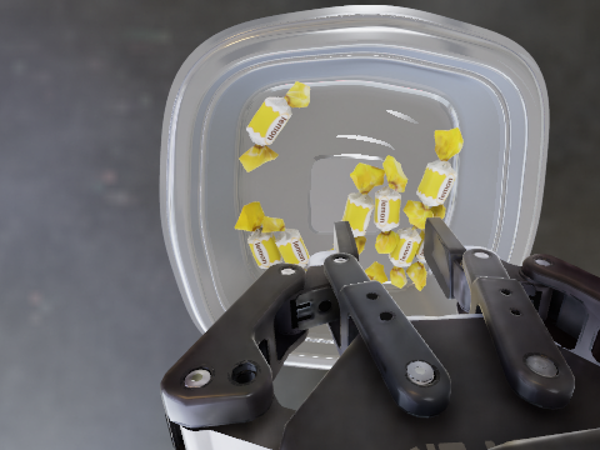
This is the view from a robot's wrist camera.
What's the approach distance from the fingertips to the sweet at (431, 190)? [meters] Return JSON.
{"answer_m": 0.032}
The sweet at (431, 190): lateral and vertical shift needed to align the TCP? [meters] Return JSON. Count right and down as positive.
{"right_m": 0.031, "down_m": -0.013}
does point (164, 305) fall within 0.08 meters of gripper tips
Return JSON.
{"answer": false}
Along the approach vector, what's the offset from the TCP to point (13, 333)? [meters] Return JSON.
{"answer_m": 0.046}
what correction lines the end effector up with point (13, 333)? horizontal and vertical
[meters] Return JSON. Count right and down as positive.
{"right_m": -0.242, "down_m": 0.089}
